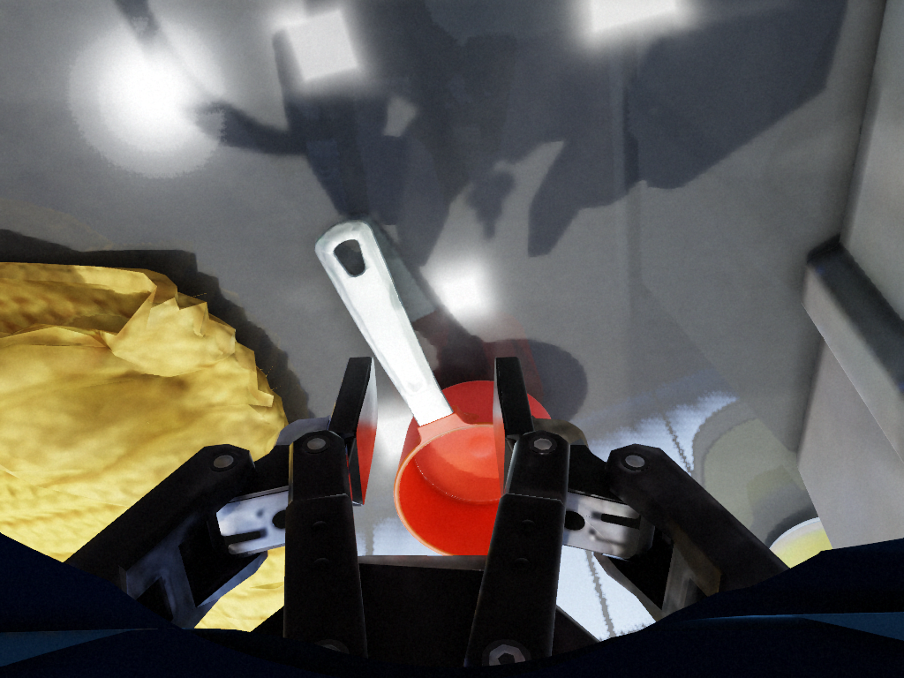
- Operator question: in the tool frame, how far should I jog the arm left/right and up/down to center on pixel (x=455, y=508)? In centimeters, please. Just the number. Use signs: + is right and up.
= (0.6, -9.0)
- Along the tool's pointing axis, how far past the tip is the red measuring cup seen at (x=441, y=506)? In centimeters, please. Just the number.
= 5.0
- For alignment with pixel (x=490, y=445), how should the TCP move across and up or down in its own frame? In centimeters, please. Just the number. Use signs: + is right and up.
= (1.9, -6.3)
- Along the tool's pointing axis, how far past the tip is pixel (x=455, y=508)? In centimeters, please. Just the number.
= 5.2
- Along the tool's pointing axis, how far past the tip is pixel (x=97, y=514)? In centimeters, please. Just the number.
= 3.8
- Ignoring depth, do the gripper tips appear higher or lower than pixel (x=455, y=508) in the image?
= Higher
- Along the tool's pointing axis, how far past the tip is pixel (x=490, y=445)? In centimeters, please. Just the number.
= 5.6
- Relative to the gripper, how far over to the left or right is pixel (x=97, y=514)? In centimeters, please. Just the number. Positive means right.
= -13.0
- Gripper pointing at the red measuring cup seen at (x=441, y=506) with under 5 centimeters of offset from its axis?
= Nope
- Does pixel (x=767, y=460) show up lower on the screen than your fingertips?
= Yep
